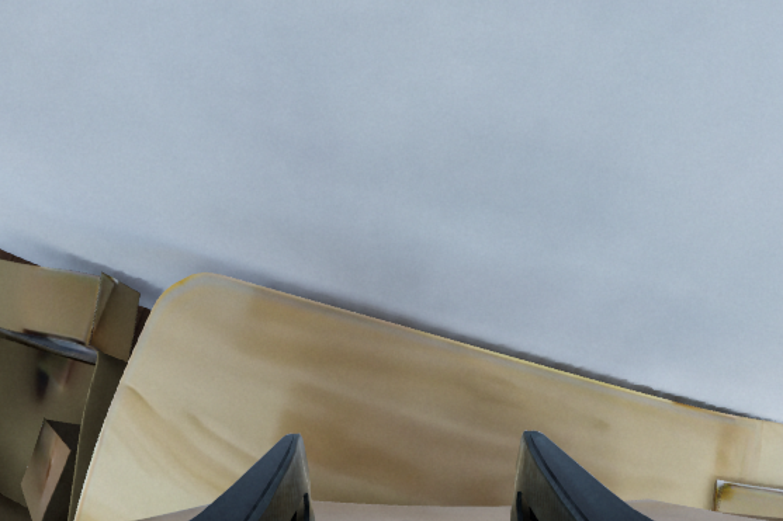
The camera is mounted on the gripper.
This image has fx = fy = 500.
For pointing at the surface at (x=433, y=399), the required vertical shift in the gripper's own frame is down.
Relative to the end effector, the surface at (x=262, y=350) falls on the left.
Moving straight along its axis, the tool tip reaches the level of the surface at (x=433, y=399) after 12 inches.
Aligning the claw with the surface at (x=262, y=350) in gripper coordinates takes 6 inches left and 8 inches down.
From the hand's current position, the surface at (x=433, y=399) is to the right.
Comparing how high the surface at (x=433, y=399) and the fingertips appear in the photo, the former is higher.
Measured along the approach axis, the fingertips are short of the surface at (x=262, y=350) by 14 inches.
